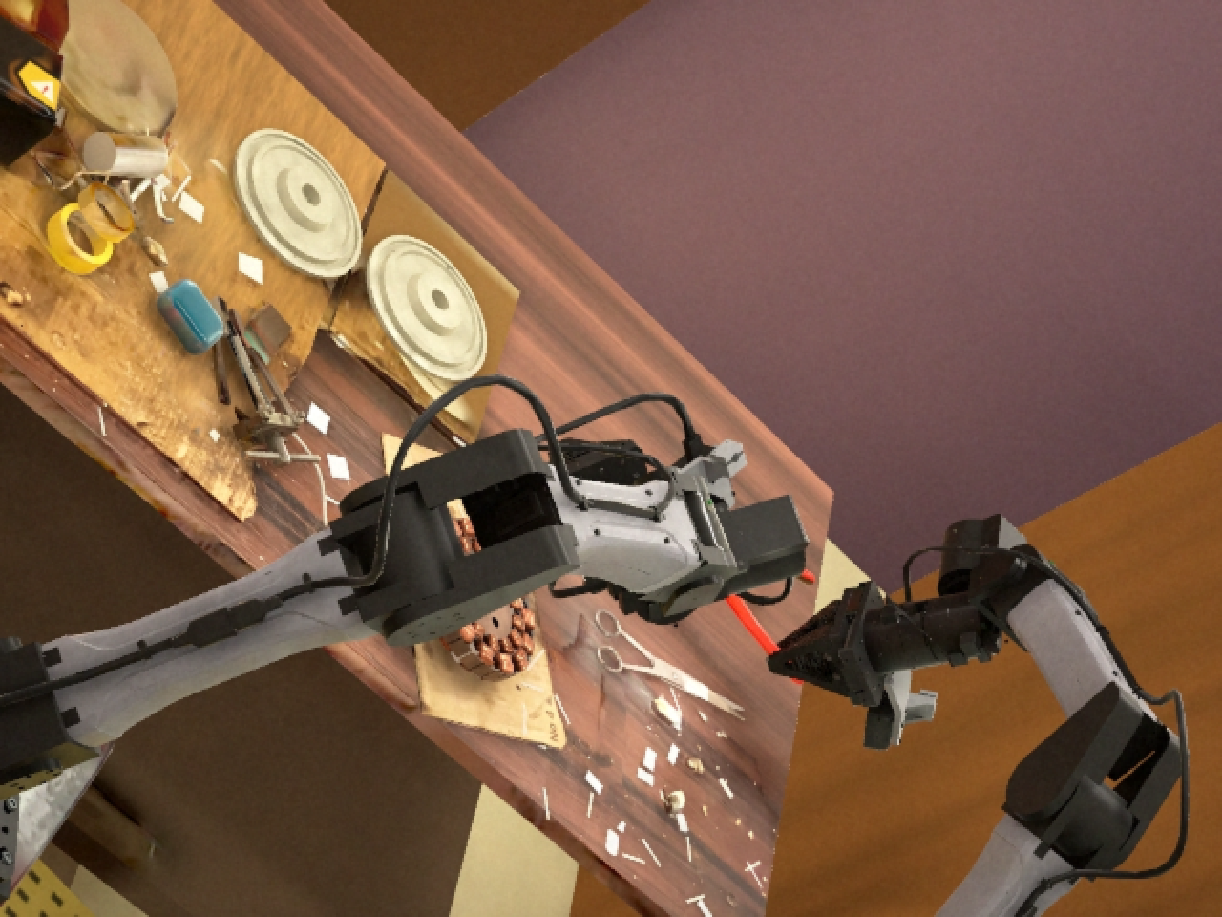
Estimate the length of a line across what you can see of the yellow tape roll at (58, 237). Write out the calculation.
Physical size ≈ 5.1 cm
Edges: (53, 214), (99, 267)
Size in the image = √((99 − 53)² + (267 − 214)²) = 70 px
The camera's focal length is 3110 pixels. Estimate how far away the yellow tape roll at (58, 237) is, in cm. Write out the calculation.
Depth = focal length × physical size ÷ size in the image = 3110 × 5.1 ÷ 70 = 226.6 cm
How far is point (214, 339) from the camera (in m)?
2.359
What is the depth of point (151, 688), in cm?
187.0
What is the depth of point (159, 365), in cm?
232.4
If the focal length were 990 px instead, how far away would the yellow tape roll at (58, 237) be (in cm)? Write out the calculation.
Depth = focal length × physical size ÷ size in the image = 990 × 5.1 ÷ 70 = 72.1 cm
